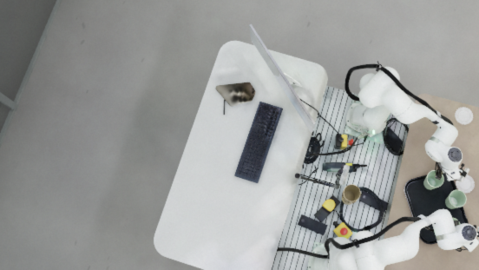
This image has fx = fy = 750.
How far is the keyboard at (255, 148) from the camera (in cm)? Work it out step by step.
Real size ≈ 43.5 cm
Edges: (246, 179), (270, 105)
Size in the image = √((270 - 246)² + (179 - 105)²) = 78 px
Distance from the camera = focal length × real size / size in the image = 750 × 43.5 / 78 = 418.3 cm
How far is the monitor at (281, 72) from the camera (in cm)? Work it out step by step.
Real size ≈ 60.9 cm
Edges: (251, 24), (315, 124)
Size in the image = √((315 - 251)² + (124 - 24)²) = 119 px
Distance from the camera = focal length × real size / size in the image = 750 × 60.9 / 119 = 383.8 cm
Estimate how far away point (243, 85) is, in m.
4.200
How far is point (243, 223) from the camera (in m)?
3.977
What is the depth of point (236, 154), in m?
4.093
